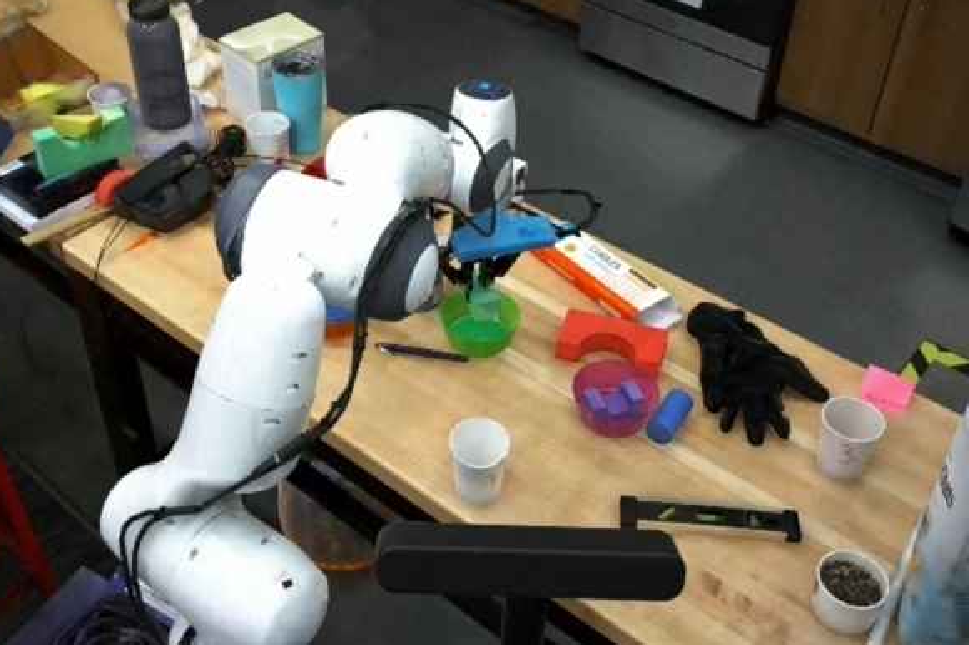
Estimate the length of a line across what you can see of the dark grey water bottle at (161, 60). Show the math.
Physical size ≈ 8.7 cm
Opposite edges: (132, 66), (183, 57)
Size in the image = √((183 - 132)² + (66 - 57)²) = 52 px
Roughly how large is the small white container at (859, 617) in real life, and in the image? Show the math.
Physical size ≈ 9.3 cm
Opposite edges: (830, 626), (865, 555)
Size in the image = √((865 - 830)² + (626 - 555)²) = 79 px
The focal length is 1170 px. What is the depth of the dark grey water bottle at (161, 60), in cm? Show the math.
Depth = focal length × physical size / size in the image = 1170 × 8.7 / 52 = 195.8 cm
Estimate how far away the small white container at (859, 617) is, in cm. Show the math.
Depth = focal length × physical size / size in the image = 1170 × 9.3 / 79 = 137.7 cm
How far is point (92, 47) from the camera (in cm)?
244.1
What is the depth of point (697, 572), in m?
1.423
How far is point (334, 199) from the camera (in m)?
1.063
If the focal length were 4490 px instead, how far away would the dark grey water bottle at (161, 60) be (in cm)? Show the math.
Depth = focal length × physical size / size in the image = 4490 × 8.7 / 52 = 751.2 cm
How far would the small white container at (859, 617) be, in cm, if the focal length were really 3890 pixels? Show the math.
Depth = focal length × physical size / size in the image = 3890 × 9.3 / 79 = 457.9 cm
